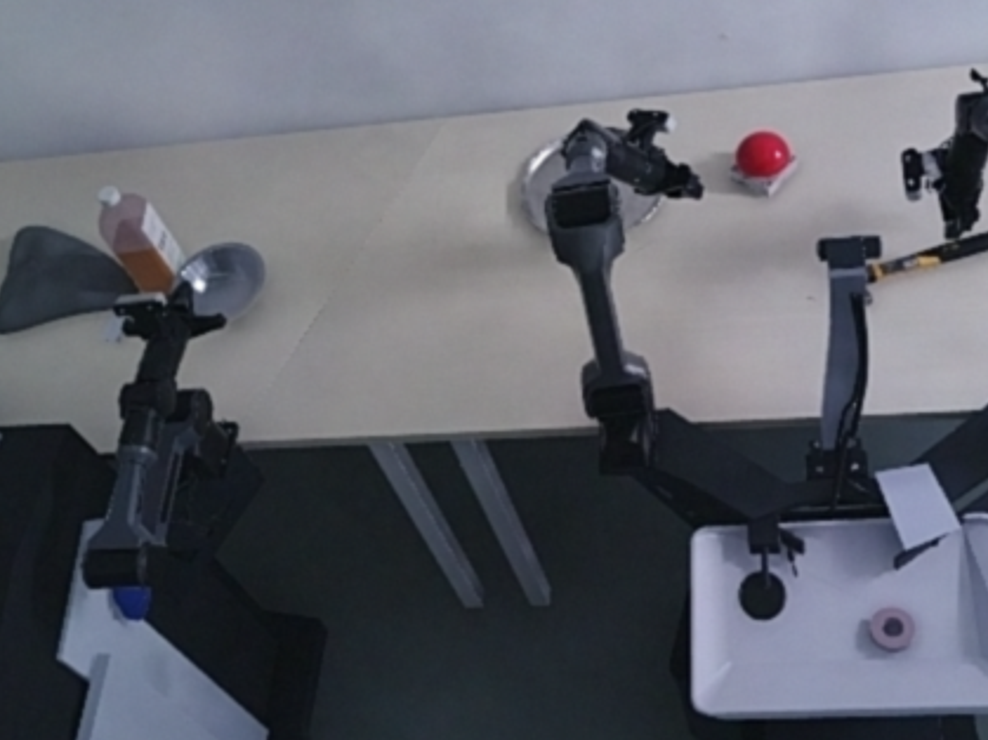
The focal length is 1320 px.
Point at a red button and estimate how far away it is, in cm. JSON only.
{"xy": [772, 159], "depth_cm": 216.1}
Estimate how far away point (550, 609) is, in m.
2.714
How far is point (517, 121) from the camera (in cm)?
241.3
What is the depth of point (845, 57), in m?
2.273
